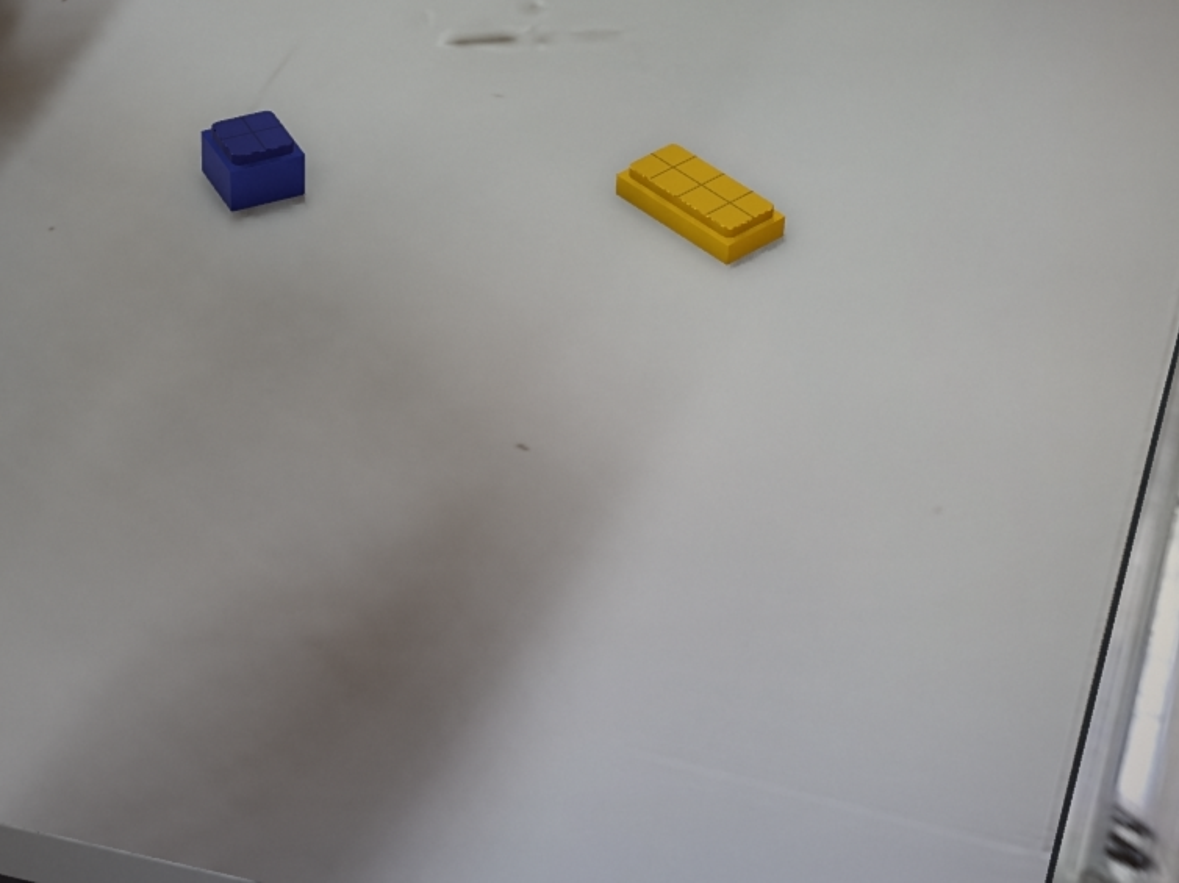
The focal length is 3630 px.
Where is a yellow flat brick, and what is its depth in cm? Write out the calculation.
Position in the image: (707, 207)
Opposite edges: (635, 161), (766, 245)
Apparent size = sqrt((766 - 635)^2 + (245 - 161)^2) = 156 px
Real size: about 6.4 cm
Depth = focal length * real size / apparent size = 3630 * 6.4 / 156 = 148.9 cm
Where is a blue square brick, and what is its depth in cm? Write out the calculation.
Position in the image: (260, 146)
Opposite edges: (242, 115), (263, 204)
Apparent size = sqrt((263 - 242)^2 + (204 - 115)^2) = 91 px
Real size: about 3.7 cm
Depth = focal length * real size / apparent size = 3630 * 3.7 / 91 = 147.6 cm
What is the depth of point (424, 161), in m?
1.462
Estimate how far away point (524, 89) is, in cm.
150.7
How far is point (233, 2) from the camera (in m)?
1.554
